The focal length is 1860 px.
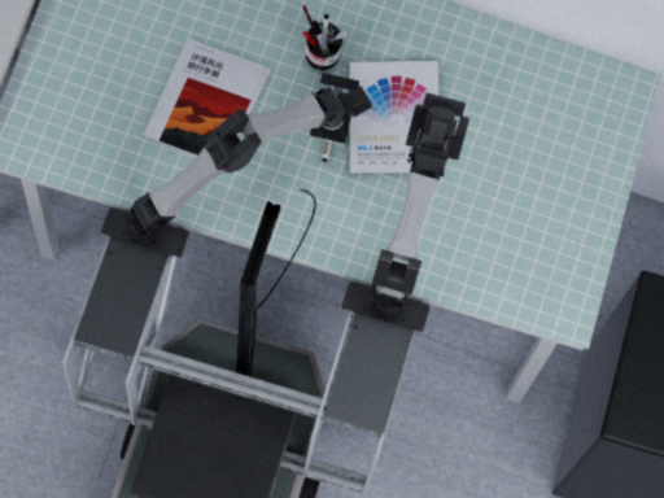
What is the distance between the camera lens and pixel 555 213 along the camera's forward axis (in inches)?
176.66

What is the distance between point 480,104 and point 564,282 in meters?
0.493

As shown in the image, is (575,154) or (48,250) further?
(48,250)

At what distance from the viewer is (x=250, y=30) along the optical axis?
180.93 inches

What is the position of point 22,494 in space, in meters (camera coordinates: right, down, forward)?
(-0.819, 0.651, 4.923)

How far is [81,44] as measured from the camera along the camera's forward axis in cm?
455.5

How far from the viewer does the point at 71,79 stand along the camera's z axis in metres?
4.523

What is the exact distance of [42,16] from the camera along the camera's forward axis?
457.3cm

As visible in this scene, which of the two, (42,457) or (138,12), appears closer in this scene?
(138,12)

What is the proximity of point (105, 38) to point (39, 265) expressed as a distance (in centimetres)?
83.8

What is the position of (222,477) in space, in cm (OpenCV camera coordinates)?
(-26.2, 54.6, 443.8)

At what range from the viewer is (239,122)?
4106 millimetres

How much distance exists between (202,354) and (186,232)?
446 mm

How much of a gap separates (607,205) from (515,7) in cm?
53.9

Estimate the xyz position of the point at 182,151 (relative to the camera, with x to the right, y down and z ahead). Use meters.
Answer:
(-0.361, -0.236, 4.477)

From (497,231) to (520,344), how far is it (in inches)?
29.84

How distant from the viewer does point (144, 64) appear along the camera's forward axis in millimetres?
4548

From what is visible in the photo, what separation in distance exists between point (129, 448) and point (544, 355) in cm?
106.1

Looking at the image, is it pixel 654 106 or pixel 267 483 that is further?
pixel 654 106

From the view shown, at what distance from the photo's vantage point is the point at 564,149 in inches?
178.86

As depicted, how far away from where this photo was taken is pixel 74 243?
16.930ft
